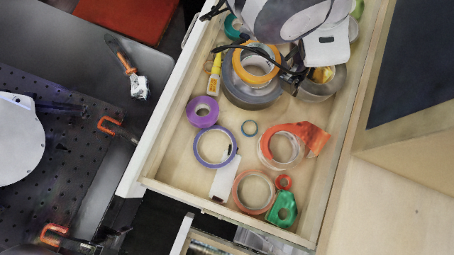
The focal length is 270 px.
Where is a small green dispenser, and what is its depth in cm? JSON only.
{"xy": [281, 195], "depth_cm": 55.8}
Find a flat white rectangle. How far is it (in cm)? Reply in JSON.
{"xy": [229, 171], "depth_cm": 58.4}
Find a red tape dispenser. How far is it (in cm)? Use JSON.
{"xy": [264, 151], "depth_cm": 54.8}
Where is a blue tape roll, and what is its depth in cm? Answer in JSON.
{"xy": [203, 132], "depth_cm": 58.6}
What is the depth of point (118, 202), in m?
1.23
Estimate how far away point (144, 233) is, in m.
1.21
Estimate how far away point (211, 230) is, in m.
1.23
